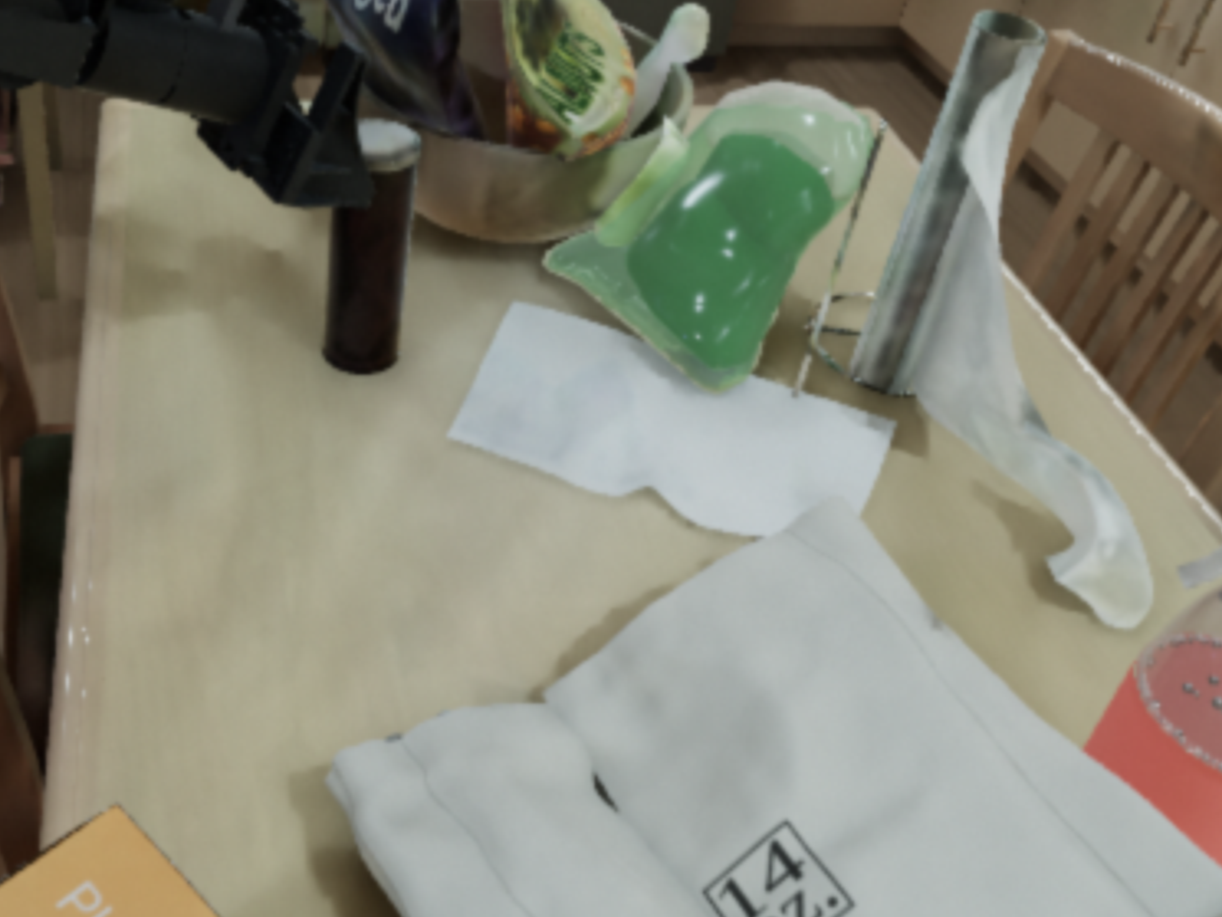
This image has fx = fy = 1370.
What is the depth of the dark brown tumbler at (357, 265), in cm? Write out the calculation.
Real span ≈ 5.3 cm
Edge pixels: (328, 262), (407, 270)
Span in the image = sqrt((407 - 328)^2 + (270 - 262)^2) = 79 px
Depth = focal length * real span / span in the image = 1370 * 5.3 / 79 = 91.9 cm
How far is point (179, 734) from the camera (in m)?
0.699
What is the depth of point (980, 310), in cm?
87.8
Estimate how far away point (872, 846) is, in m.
0.601
